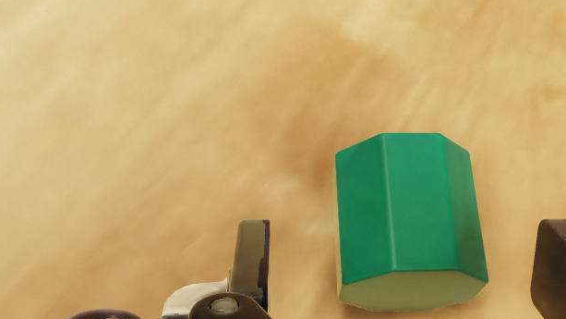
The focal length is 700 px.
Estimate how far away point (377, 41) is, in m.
0.241
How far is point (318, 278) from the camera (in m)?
0.202
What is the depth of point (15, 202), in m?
0.210
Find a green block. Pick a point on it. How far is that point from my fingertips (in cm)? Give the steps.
Where the fingertips would meet: at (398, 245), depth ≈ 17.0 cm
Green block: at (409, 185), depth ≈ 17.5 cm
Ahead = object depth − fingertip depth = 17.5 − 17.0 = 0.5 cm
Right of the fingertips ≈ 0.3 cm
Down from the fingertips ≈ -1.5 cm
Straight-line distance = √(ahead² + right² + down²) = √(0.5² + 0.3² + (-1.5)²) = 1.6 cm
